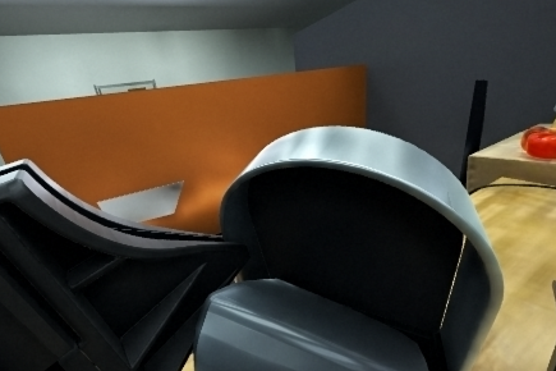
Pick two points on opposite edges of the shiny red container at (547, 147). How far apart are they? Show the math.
Actual span ≈ 11.9 cm
Edges: (549, 158), (551, 128)
Span in the image = sqrt((551 - 549)^2 + (158 - 128)^2) = 30 px
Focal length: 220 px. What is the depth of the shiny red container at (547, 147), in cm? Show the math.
Depth = focal length * actual span / span in the image = 220 * 11.9 / 30 = 87.3 cm
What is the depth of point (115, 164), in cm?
145.2
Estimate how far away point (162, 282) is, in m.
0.10
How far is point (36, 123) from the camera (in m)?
1.24
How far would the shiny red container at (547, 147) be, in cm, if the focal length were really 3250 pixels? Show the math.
Depth = focal length * actual span / span in the image = 3250 * 11.9 / 30 = 1289.2 cm
